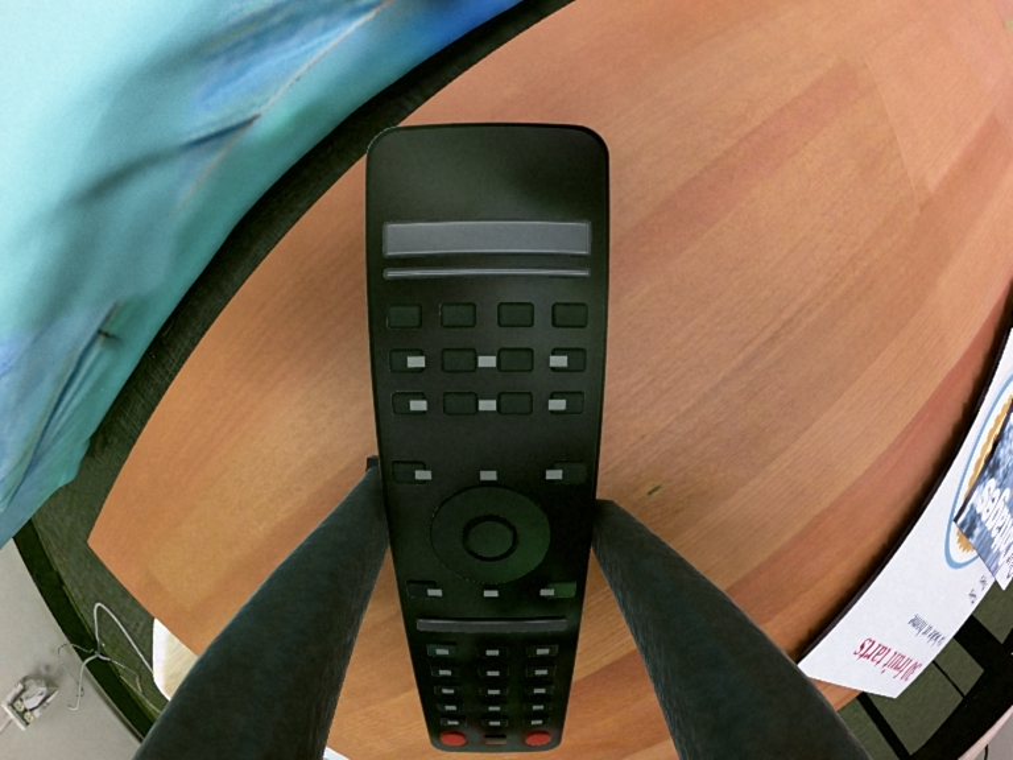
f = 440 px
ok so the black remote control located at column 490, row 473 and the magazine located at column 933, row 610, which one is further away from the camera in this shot The magazine
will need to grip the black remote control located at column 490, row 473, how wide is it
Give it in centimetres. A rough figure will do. 4 cm
